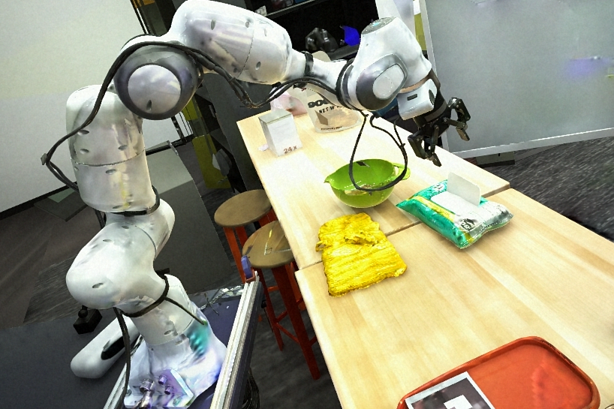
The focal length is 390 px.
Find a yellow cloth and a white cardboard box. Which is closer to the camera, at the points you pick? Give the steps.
Yellow cloth: at (369, 248), depth ≈ 93.0 cm
White cardboard box: at (287, 132), depth ≈ 164.8 cm
Comparison: 93.0 < 164.8
Closer: yellow cloth
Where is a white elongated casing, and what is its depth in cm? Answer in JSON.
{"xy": [83, 366], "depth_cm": 93.8}
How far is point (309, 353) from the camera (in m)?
1.732
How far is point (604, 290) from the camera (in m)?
0.671
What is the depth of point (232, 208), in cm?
209.0
